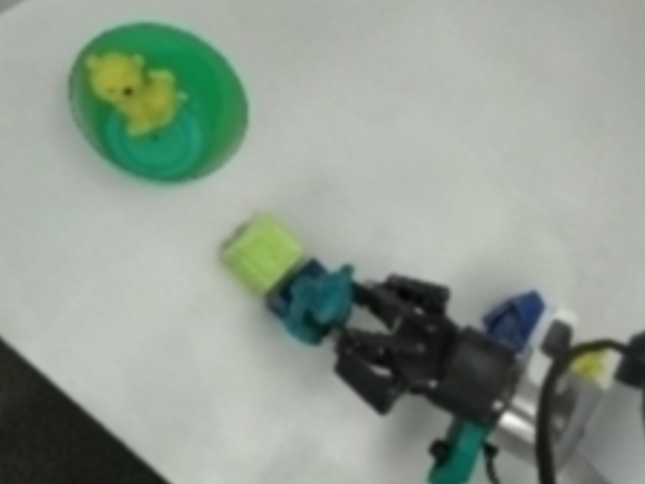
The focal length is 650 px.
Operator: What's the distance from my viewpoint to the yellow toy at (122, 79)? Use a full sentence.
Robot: From the viewpoint of this photo, the yellow toy at (122, 79) is 0.577 m away.
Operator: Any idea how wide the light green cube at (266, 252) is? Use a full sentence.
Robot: The span of the light green cube at (266, 252) from edge to edge is 0.073 m.
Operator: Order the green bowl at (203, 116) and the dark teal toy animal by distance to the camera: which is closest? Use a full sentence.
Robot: Comparing the green bowl at (203, 116) and the dark teal toy animal, the smaller distance from the camera belongs to the dark teal toy animal.
